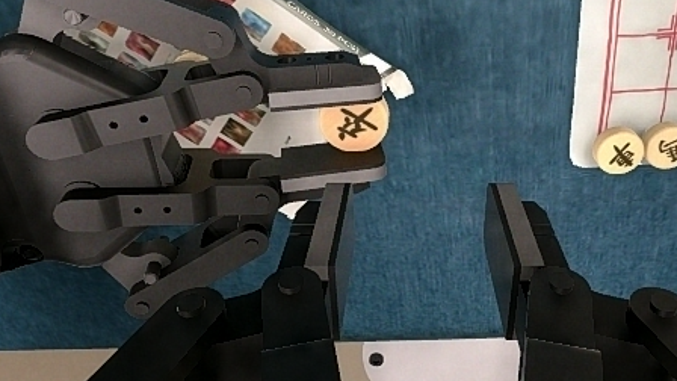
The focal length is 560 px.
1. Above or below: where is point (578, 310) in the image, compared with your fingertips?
below
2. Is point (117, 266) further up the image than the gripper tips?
no
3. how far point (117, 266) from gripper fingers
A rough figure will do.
12 cm
